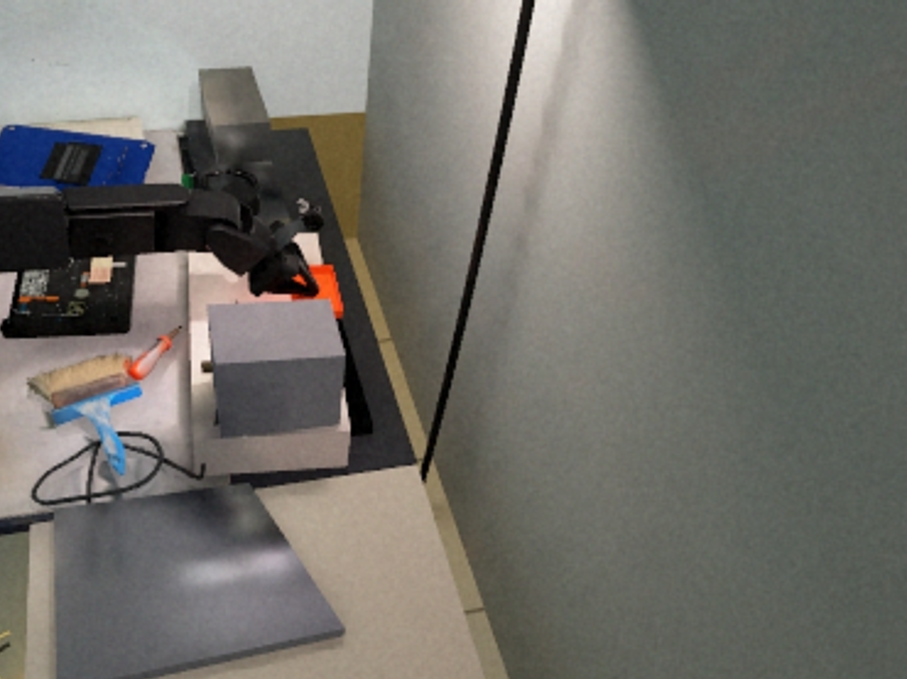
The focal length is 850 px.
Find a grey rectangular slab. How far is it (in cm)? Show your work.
Position in the image: (185, 587)
Endpoints: (54, 604), (293, 551)
Apparent span = √((293 - 54)² + (604 - 551)²) = 245 px
True span ≈ 27.2 cm
Distance from the camera = focal length × true span / apparent span = 850 × 27.2 / 245 = 94.4 cm
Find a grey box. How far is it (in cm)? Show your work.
Position in the image: (275, 388)
Endpoints: (269, 302), (277, 431)
Apparent span = √((277 - 269)² + (431 - 302)²) = 129 px
True span ≈ 16.0 cm
Distance from the camera = focal length × true span / apparent span = 850 × 16.0 / 129 = 105.4 cm
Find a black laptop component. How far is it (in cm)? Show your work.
Position in the image: (82, 160)
Endpoints: (47, 159), (95, 166)
Apparent span = √((95 - 47)² + (166 - 159)²) = 49 px
True span ≈ 8.2 cm
Distance from the camera = focal length × true span / apparent span = 850 × 8.2 / 49 = 142.2 cm
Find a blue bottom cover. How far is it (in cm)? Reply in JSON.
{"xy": [30, 150], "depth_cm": 145.5}
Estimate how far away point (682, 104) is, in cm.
66.7
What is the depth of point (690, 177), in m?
0.670
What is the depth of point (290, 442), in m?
1.083
